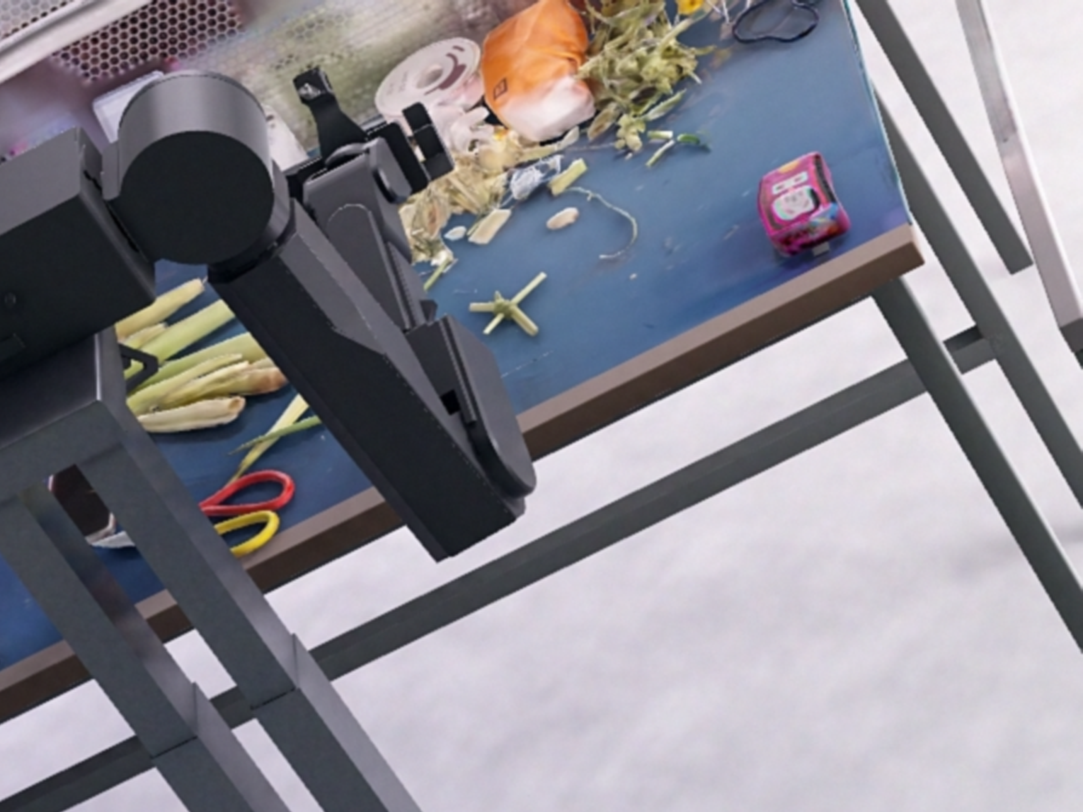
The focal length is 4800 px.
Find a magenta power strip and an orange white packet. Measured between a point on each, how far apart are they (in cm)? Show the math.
Magenta power strip: pixel (809, 211), depth ~ 416.2 cm
Orange white packet: pixel (523, 87), depth ~ 451.7 cm
Gap in the image plane ~ 27.8 cm
Depth gap = 451.7 - 416.2 = 35.5 cm
Total distance = sqrt(gap in the image plane**2 + depth gap**2) = sqrt(27.8**2 + 35.5**2) = 45.1 cm
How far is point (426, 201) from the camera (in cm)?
453.2
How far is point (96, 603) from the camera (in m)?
3.809
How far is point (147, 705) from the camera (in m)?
3.869
